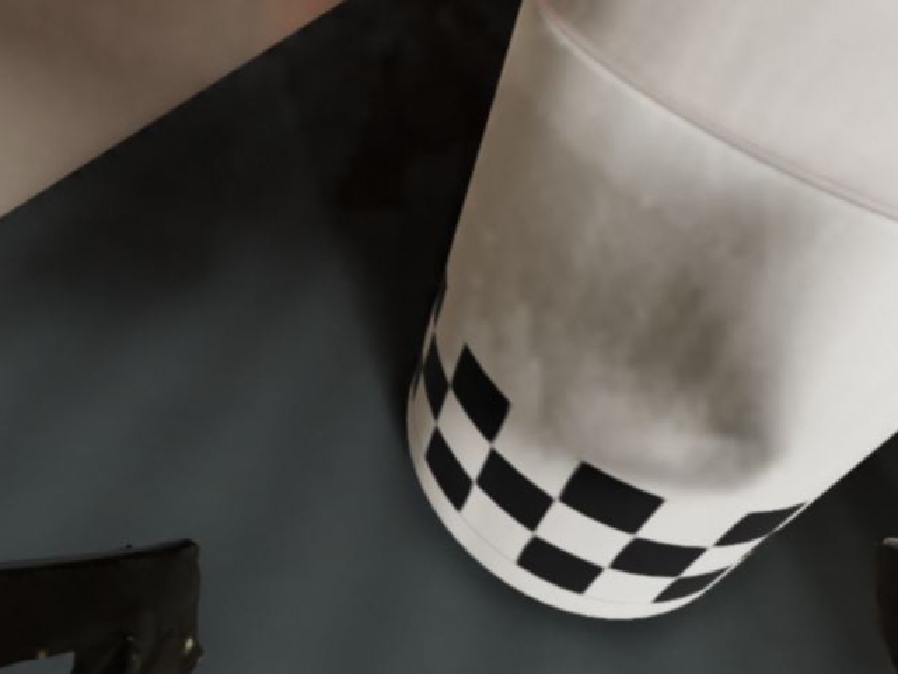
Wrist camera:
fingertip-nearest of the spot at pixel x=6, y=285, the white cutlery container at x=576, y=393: The white cutlery container at x=576, y=393.
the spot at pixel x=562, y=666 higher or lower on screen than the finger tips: Lower.
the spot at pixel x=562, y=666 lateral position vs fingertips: Right 0.3in.
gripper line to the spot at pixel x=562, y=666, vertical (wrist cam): Down 2.0in.
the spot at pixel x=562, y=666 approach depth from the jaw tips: 2.4in.
